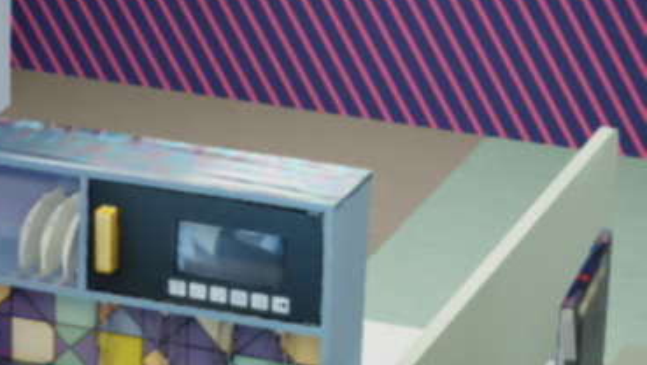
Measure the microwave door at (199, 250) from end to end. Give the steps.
Actual size ≈ 24.4 cm
Opposite edges: (89, 234), (322, 269)
Size in pixels = √((322 − 89)² + (269 − 234)²) = 236 px
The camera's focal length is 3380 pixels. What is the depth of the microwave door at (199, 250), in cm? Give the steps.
Depth = focal length × actual size ÷ size in pixels = 3380 × 24.4 ÷ 236 = 349.5 cm
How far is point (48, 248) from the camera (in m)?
3.534
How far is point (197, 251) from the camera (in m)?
3.437
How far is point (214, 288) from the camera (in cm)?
343.3
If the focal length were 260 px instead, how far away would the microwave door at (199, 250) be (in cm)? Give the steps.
Depth = focal length × actual size ÷ size in pixels = 260 × 24.4 ÷ 236 = 26.9 cm
